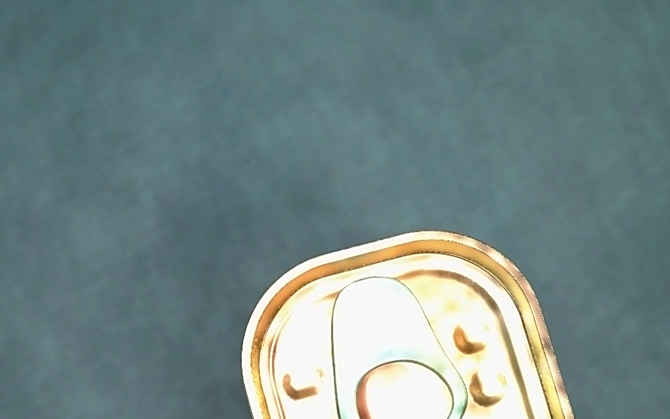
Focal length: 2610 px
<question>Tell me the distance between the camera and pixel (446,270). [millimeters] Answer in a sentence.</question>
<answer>Relative to the camera, pixel (446,270) sits at a depth of 466 mm.</answer>
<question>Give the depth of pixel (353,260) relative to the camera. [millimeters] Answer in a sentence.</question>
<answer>The distance between the lens and pixel (353,260) is 463 mm.</answer>
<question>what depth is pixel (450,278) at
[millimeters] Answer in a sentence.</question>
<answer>Relative to the camera, pixel (450,278) sits at a depth of 465 mm.</answer>
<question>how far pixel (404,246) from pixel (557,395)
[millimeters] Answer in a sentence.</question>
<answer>The vector from pixel (404,246) to pixel (557,395) has a length of 38 mm.</answer>
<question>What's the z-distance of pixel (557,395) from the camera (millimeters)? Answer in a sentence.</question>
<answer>Pixel (557,395) lies at roughly 455 mm from the camera.</answer>
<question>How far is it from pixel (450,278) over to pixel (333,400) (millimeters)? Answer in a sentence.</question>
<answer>The real-world distance between pixel (450,278) and pixel (333,400) is approximately 30 mm.</answer>
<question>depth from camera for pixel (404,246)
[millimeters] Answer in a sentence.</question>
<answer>The depth at pixel (404,246) is 464 mm.</answer>
